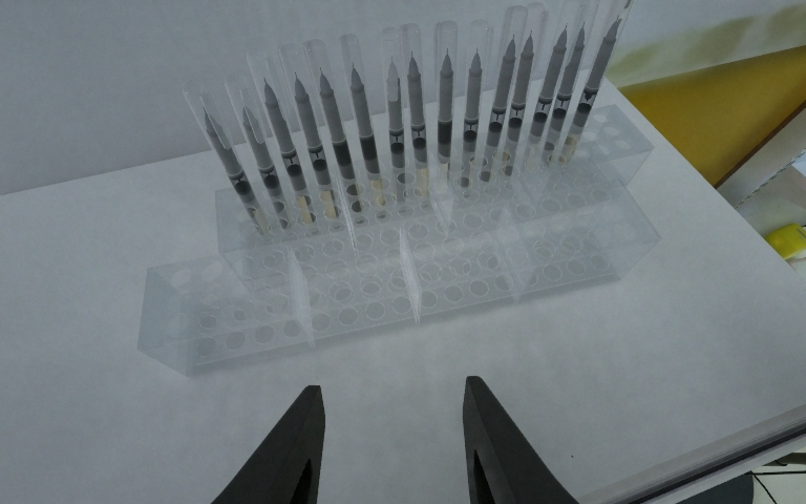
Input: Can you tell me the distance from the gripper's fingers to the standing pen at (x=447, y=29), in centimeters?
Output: 18.6 cm
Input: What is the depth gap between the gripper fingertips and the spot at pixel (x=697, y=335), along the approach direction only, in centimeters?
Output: 13.1 cm
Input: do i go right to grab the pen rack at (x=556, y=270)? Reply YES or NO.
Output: YES
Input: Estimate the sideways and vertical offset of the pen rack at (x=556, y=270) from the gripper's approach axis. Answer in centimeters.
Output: right: 11.4 cm, down: 8.1 cm
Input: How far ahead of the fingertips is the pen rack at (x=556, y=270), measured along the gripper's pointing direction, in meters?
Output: 0.174 m
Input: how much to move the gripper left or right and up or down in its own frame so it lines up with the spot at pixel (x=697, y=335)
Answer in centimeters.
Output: right: 19.9 cm, down: 10.5 cm
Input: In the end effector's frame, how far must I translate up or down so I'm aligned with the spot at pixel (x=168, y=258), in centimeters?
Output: down: 7.9 cm
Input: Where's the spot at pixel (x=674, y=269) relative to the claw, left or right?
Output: right
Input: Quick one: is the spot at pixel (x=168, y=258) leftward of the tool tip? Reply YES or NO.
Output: YES
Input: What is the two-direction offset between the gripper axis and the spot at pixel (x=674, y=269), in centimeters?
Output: right: 20.2 cm, down: 8.2 cm
